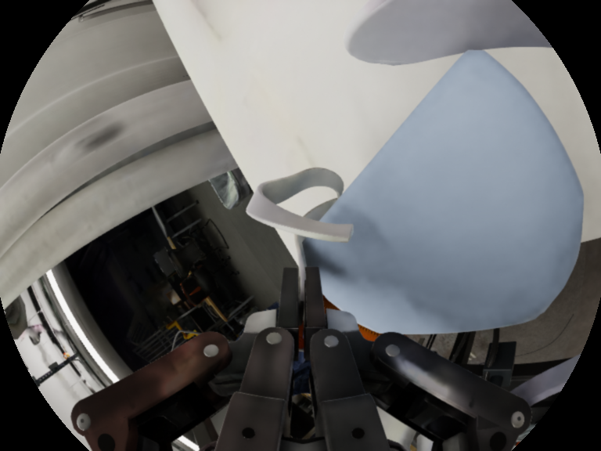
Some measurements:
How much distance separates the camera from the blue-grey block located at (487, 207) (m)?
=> 0.036
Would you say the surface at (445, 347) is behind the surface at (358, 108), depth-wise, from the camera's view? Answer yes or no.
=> Yes
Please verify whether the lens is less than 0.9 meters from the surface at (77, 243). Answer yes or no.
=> Yes
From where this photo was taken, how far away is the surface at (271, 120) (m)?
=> 0.257
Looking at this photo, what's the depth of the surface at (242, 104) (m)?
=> 0.277
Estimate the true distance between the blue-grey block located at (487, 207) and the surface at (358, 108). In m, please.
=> 0.174
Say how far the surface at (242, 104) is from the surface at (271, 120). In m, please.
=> 0.068
